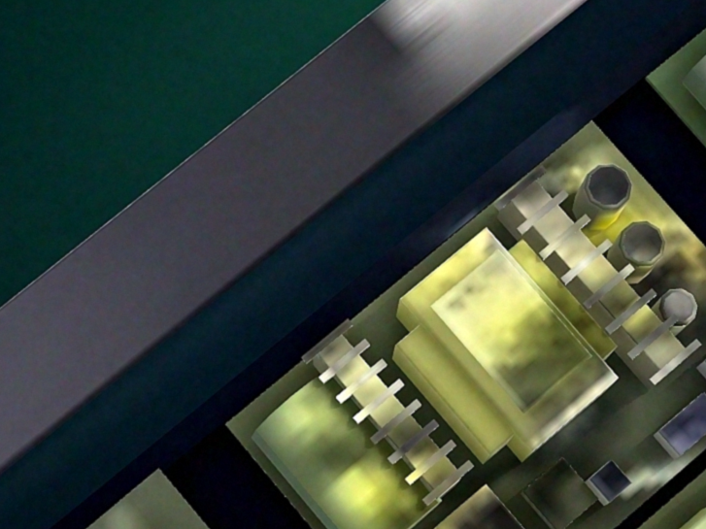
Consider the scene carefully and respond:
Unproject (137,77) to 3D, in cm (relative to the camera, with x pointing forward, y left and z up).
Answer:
(65.0, 7.2, 6.3)

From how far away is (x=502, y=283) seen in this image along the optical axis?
399 millimetres

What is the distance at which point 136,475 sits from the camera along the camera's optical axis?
415 millimetres

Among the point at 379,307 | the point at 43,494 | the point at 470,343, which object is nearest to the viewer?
the point at 470,343

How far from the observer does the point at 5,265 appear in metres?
0.636

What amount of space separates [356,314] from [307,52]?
0.244 meters

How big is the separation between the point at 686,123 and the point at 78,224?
0.264 m

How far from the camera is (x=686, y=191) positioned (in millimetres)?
433

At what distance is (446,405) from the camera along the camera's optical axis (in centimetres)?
40.1

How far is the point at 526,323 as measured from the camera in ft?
1.303

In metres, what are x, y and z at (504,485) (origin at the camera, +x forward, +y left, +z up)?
(0.415, -0.032, -0.047)

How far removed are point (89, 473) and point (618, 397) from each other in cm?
25.0

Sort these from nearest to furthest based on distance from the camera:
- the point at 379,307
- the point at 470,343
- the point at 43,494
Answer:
the point at 470,343, the point at 379,307, the point at 43,494

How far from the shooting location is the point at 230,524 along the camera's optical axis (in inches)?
16.37

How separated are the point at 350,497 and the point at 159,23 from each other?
11.70 inches

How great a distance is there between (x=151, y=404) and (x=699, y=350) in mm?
250

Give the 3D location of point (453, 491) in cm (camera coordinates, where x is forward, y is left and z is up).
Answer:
(41.4, -2.2, -4.8)

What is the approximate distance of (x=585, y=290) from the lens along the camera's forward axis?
1.333 feet

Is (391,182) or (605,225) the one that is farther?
(391,182)

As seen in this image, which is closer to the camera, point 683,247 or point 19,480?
point 683,247

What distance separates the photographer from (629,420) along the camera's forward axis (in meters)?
0.418

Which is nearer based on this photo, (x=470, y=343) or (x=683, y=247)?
(x=470, y=343)

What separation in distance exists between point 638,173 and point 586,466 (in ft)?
0.217
